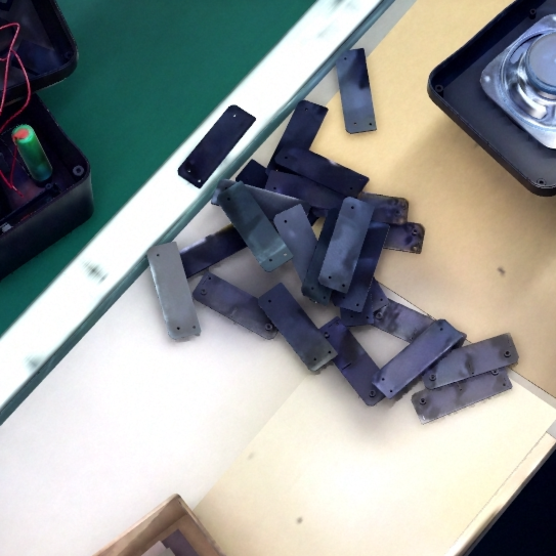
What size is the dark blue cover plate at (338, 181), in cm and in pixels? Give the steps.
Real span ≈ 8.5 cm
Edge pixels: (279, 151), (362, 189)
Apparent span = sqrt((362 - 279)^2 + (189 - 151)^2) = 91 px
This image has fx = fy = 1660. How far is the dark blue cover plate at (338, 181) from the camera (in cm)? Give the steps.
Depth = focal length * real span / apparent span = 1660 * 8.5 / 91 = 155.1 cm
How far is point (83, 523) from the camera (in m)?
1.393
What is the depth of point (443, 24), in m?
1.532
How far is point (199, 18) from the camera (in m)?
1.558
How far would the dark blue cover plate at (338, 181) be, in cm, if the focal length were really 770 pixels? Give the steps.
Depth = focal length * real span / apparent span = 770 * 8.5 / 91 = 71.9 cm
